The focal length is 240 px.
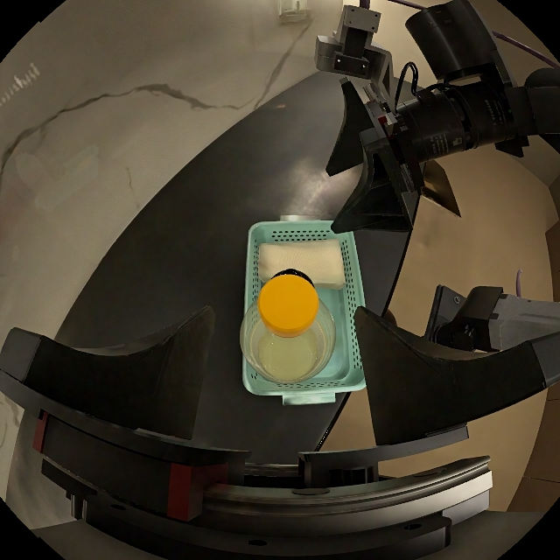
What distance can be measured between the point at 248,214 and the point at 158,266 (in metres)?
0.213

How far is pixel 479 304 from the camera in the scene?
24.6 centimetres

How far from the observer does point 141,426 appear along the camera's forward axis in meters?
0.064

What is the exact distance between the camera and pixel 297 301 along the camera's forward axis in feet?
0.415

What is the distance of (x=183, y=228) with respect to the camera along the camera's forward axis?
0.484 meters

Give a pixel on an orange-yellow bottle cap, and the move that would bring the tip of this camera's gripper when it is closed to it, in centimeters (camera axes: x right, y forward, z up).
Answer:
(280, 310), offset (-0.2, -1.4, -0.2)

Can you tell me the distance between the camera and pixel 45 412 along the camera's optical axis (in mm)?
23

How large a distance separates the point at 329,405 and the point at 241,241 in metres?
0.334

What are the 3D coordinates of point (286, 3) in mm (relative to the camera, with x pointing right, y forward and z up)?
(22, 431, 917)

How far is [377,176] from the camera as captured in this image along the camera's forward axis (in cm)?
15.4

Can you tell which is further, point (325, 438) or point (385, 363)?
point (325, 438)

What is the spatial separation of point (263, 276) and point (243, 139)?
45.6cm

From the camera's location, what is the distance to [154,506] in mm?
18

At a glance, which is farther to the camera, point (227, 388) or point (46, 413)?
point (227, 388)

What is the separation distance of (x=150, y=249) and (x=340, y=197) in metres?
0.429

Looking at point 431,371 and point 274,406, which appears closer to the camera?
point 431,371

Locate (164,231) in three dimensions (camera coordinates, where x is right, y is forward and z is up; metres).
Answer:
(-0.251, 0.484, 0.106)

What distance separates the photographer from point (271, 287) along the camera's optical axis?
0.130m
